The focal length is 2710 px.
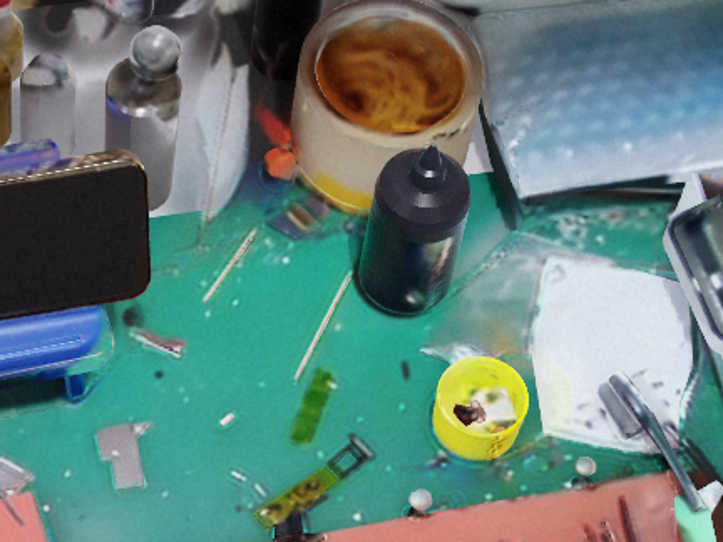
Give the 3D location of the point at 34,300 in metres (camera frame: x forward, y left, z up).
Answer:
(1.159, 0.140, -0.013)

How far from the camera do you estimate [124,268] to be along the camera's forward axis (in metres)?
1.165

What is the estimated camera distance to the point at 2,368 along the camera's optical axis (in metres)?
1.154

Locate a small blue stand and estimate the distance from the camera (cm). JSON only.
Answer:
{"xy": [17, 338], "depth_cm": 116.2}

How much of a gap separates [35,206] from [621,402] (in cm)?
28.1

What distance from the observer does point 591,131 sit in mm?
1254

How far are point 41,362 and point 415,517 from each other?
178 millimetres

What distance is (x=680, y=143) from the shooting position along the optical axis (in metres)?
1.258

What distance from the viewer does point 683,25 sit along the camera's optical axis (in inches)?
50.65

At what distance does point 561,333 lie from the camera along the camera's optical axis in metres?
1.251

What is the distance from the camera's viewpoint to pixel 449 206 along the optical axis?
118.7 centimetres

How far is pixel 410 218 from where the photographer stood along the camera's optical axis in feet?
3.889

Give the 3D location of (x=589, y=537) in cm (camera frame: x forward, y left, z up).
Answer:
(119.3, -10.0, -11.7)
